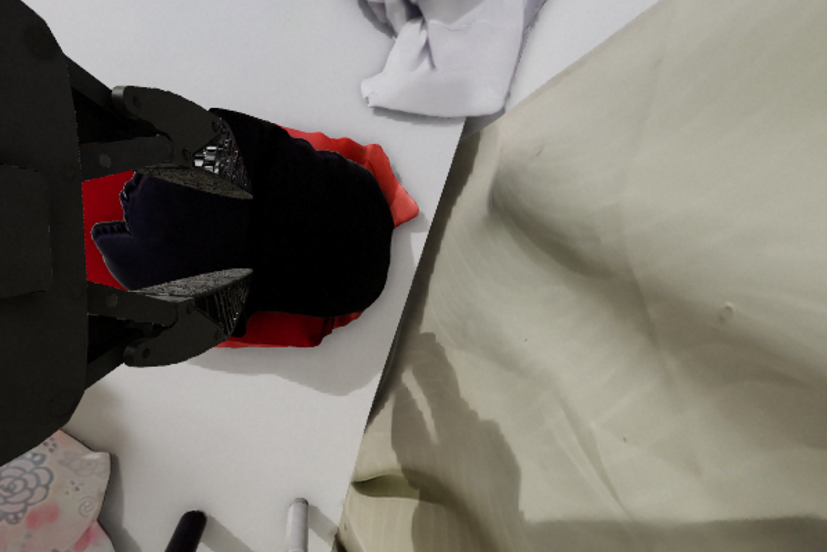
> State the distance between the gripper fingertips and the black thread spool located at (188, 541). Reply in plain English.
roughly 25.8 centimetres
> Along the gripper's pointing direction, would the spot at (351, 31) lie beyond a 4 centimetres advance? Yes or no?
Yes.
> what's the forward distance to the spot at (412, 188) from the fingertips along the approach axis
Reply in plain English.
The spot at (412, 188) is 11.2 centimetres ahead.
> Estimate the gripper-frame move that brings the fingertips to the spot at (486, 163). Reply in plain English.
16.5 centimetres right, 6.2 centimetres up and 11.7 centimetres forward.
> Is the spot at (351, 31) sitting left or right of the fingertips? Reply in plain English.
Right for the spot at (351, 31).
